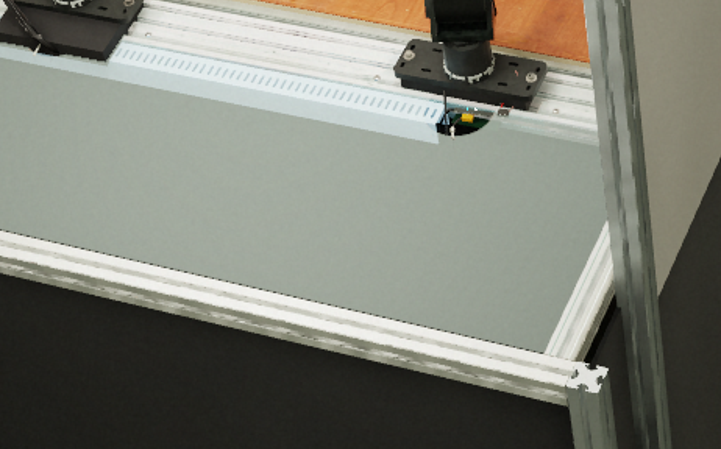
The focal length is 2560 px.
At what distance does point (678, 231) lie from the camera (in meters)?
3.247

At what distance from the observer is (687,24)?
3097 mm

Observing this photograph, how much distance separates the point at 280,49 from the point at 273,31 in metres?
0.038

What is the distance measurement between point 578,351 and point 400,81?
54.6cm

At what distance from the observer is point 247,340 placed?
3311 millimetres

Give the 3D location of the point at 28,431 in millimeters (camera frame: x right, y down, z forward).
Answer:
(-480, 299, 3708)

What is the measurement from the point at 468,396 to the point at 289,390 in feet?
0.901

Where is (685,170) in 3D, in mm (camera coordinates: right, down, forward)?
(409, -68, 3224)

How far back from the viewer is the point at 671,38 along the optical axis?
304.6 centimetres

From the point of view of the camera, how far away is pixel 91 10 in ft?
11.802

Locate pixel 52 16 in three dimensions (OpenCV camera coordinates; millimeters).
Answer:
(-435, -294, 3615)

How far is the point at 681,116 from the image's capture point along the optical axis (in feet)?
10.343

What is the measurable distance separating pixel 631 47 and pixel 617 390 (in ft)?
1.783

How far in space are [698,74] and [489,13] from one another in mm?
302

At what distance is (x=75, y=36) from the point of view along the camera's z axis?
3.577 m

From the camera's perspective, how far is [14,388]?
11.934ft

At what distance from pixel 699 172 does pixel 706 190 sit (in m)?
0.174

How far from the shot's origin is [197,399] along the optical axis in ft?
11.363
